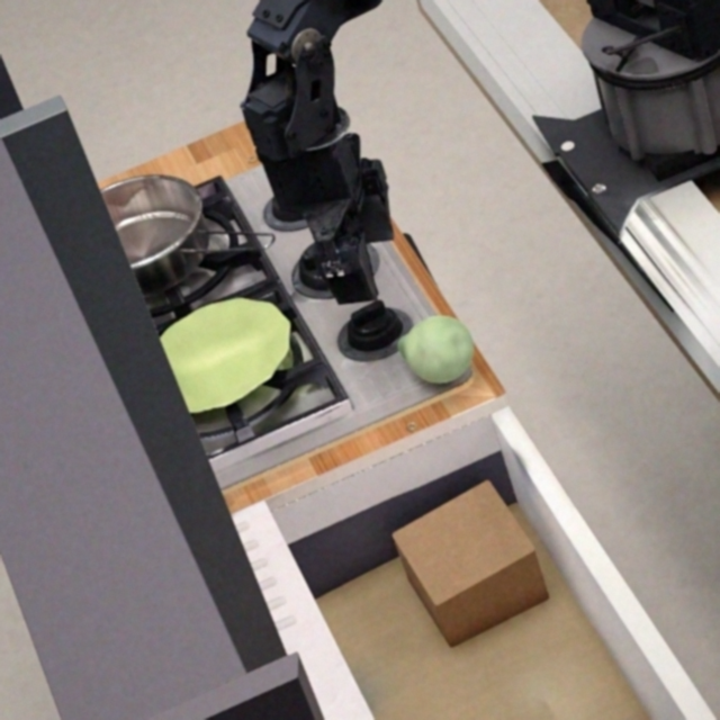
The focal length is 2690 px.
- Let me know the depth of the yellow green plate seen at (226, 348).
- 1.68m
- From the camera's point of view, is the knob seen at (366, 327) more than 2m away? Reply YES or NO.
- NO
- Tell me the distance from the viewpoint to the cardboard block seen at (483, 574).
- 1.59m
- I want the one farther from the camera, the green pear seen at (428, 343) or point (132, 396).
- the green pear seen at (428, 343)
- Not the pixel distance, the real one: how far is the green pear seen at (428, 343) from the cardboard block seen at (483, 574)?
- 0.14m
